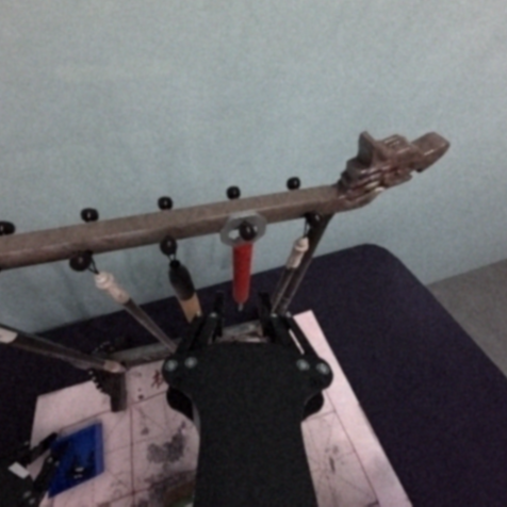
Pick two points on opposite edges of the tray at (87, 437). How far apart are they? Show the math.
True size ≈ 6.4 cm
Edges: (64, 436), (84, 482)
Size in pixels = sqrt((84 - 64)^2 + (482 - 436)^2) = 50 px
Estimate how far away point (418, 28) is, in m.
0.20
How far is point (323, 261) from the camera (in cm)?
51.1
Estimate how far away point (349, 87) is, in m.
0.23
